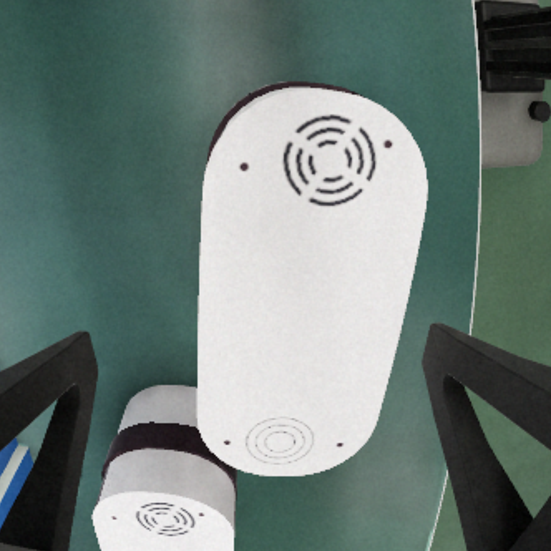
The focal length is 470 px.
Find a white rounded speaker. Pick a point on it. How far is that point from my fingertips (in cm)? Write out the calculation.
Where the fingertips would meet: at (261, 350), depth ≈ 11.8 cm
White rounded speaker: at (339, 249), depth ≈ 16.3 cm
Ahead = object depth − fingertip depth = 16.3 − 11.8 = 4.5 cm
Right of the fingertips ≈ 2.8 cm
Down from the fingertips ≈ -2.4 cm
Straight-line distance = √(ahead² + right² + down²) = √(4.5² + 2.8² + (-2.4)²) = 5.8 cm
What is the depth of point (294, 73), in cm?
22.9
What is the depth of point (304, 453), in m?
0.20
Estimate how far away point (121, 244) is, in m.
0.26
